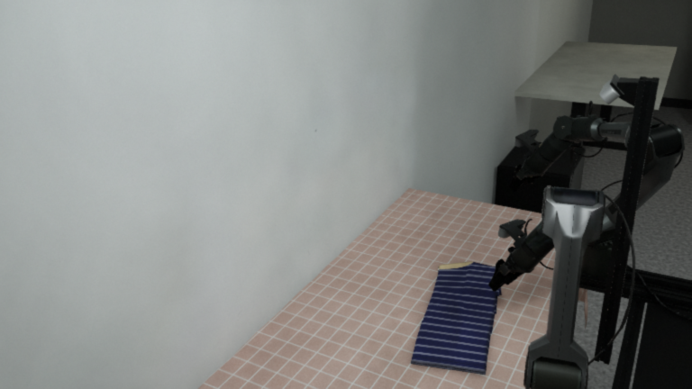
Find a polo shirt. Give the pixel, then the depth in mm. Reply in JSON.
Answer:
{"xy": [462, 312], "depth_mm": 1414}

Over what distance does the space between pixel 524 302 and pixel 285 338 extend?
1.881 ft

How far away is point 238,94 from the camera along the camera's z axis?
1.19 meters

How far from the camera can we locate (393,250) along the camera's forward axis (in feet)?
5.61

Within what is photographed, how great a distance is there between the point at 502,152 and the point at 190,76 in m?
2.43

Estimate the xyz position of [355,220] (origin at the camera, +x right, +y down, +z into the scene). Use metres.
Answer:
(0.027, 0.074, 1.763)

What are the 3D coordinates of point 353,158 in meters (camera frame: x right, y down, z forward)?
(0.021, -0.098, 1.688)

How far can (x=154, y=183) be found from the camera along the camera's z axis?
103.4cm

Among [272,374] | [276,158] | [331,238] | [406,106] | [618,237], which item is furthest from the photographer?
[406,106]

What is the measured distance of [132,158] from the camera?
981mm

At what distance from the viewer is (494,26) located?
270.8cm

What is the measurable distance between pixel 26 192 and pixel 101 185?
12.4cm

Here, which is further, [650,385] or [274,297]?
[274,297]

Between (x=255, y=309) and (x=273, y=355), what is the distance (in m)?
0.12

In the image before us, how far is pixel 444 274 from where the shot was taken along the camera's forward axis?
61.73 inches

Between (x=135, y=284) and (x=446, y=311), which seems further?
(x=446, y=311)

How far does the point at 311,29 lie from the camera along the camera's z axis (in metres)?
1.39

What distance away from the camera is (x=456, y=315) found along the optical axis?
4.608 ft
